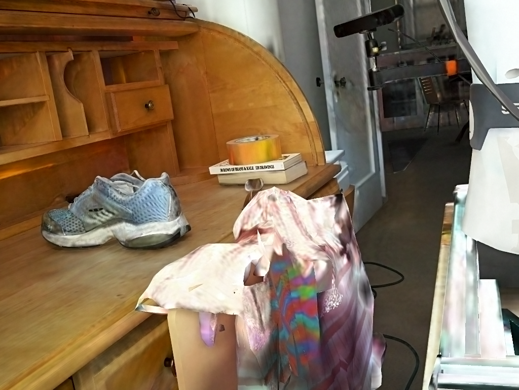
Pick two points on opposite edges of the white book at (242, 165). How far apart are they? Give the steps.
Actual size ≈ 20.5 cm
Edges: (209, 168), (301, 160)
Size in the image = √((301 - 209)² + (168 - 160)²) = 92 px
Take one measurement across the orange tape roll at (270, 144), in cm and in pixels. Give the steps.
Actual size ≈ 11.5 cm
Edges: (227, 153), (280, 146)
Size in the image = √((280 - 227)² + (153 - 146)²) = 53 px
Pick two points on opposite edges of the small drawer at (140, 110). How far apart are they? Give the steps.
Actual size ≈ 8.1 cm
Edges: (136, 88), (143, 126)
Size in the image = √((143 - 136)² + (126 - 88)²) = 39 px
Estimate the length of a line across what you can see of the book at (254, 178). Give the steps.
Actual size ≈ 19.8 cm
Edges: (219, 184), (307, 170)
Size in the image = √((307 - 219)² + (184 - 170)²) = 89 px
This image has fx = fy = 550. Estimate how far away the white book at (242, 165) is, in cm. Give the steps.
Depth = focal length · actual size / size in the image = 550 · 20.5 / 92 = 122.6 cm
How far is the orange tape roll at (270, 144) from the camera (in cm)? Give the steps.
Depth = focal length · actual size / size in the image = 550 · 11.5 / 53 = 119.3 cm
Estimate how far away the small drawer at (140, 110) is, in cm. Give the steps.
Depth = focal length · actual size / size in the image = 550 · 8.1 / 39 = 114.2 cm
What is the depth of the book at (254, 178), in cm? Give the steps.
Depth = focal length · actual size / size in the image = 550 · 19.8 / 89 = 122.4 cm
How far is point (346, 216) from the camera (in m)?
0.614
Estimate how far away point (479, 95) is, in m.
0.459
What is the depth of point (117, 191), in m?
0.798
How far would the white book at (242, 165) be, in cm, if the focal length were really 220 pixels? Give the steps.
Depth = focal length · actual size / size in the image = 220 · 20.5 / 92 = 49.0 cm
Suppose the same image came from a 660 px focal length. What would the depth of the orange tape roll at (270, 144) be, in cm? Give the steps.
Depth = focal length · actual size / size in the image = 660 · 11.5 / 53 = 143.2 cm
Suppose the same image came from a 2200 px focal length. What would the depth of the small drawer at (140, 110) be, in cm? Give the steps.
Depth = focal length · actual size / size in the image = 2200 · 8.1 / 39 = 456.9 cm
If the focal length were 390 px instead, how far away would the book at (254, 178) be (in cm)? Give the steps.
Depth = focal length · actual size / size in the image = 390 · 19.8 / 89 = 86.8 cm
